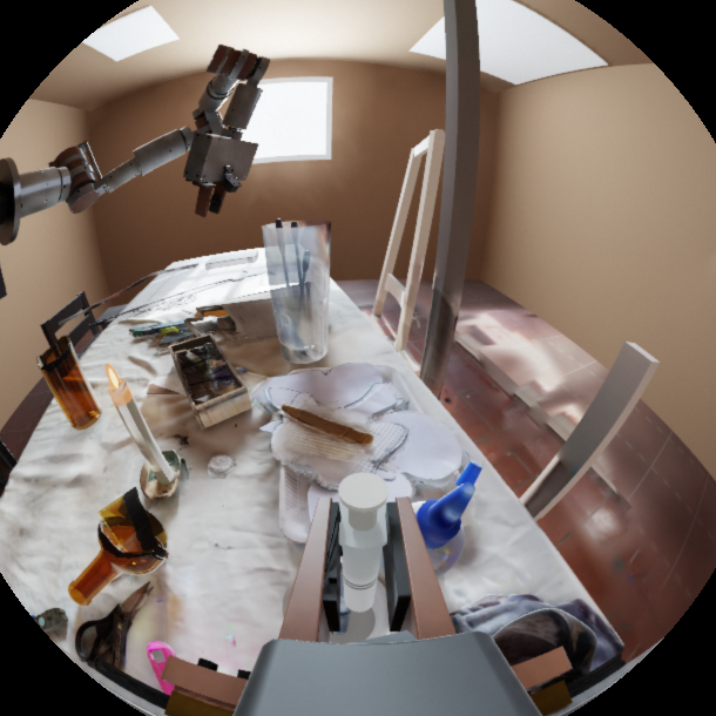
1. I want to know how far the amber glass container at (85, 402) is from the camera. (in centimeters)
Depth: 32.1 cm.
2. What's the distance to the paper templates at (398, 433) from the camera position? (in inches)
13.9 in.
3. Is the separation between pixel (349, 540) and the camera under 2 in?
no
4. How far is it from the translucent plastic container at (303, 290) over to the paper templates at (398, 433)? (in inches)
I get 10.2 in.
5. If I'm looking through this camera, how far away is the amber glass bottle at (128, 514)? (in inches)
It's roughly 6.9 in from the lens.
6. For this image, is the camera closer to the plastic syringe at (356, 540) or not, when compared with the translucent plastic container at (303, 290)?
yes
